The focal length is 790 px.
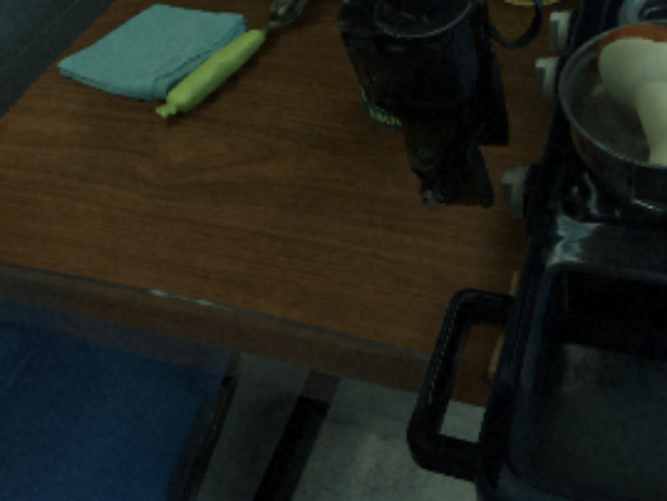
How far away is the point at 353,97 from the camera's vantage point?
0.511 meters

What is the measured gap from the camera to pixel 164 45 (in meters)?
0.582

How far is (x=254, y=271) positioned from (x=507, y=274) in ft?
0.438

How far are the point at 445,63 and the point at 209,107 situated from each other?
25.8 centimetres

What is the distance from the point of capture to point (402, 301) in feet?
1.313

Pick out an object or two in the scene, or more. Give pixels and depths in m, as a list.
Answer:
- toy food (638, 80): 0.335 m
- blue cloth (152, 55): 0.575 m
- spoon (278, 13): 0.581 m

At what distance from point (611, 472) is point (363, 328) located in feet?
0.432

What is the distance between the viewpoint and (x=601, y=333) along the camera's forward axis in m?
0.350

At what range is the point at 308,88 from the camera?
0.527 m

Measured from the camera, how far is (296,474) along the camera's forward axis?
108.9 centimetres

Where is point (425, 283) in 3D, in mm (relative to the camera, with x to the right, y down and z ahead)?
(47, 16, 404)

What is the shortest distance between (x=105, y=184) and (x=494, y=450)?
12.14 inches

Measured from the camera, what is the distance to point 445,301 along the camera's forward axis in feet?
1.297

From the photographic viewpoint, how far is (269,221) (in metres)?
0.453

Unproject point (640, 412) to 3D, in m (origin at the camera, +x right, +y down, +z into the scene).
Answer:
(0.124, 0.064, 0.325)
